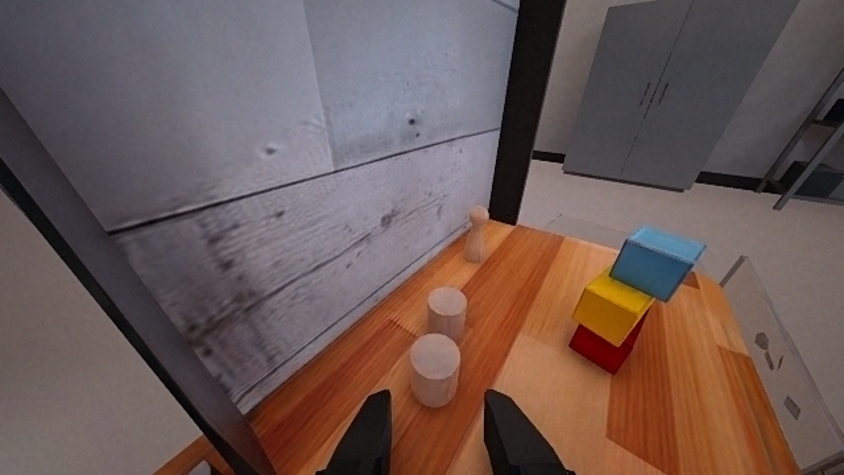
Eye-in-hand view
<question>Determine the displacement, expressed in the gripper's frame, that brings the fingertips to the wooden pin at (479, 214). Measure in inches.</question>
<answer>The gripper should go 1.9in right, 3.6in up and 5.4in forward.</answer>
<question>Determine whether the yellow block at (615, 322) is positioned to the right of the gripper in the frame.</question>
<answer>yes</answer>
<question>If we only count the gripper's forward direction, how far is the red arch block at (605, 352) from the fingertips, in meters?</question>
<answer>0.044m from the fingertips.</answer>
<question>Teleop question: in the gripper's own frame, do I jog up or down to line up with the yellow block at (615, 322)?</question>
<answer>In the tool frame, the vertical direction toward the yellow block at (615, 322) is up.</answer>
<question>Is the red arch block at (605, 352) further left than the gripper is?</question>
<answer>no</answer>
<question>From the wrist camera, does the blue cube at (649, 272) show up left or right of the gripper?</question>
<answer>Pretty sure it's right.</answer>
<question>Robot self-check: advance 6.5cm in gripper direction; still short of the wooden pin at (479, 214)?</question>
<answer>yes</answer>
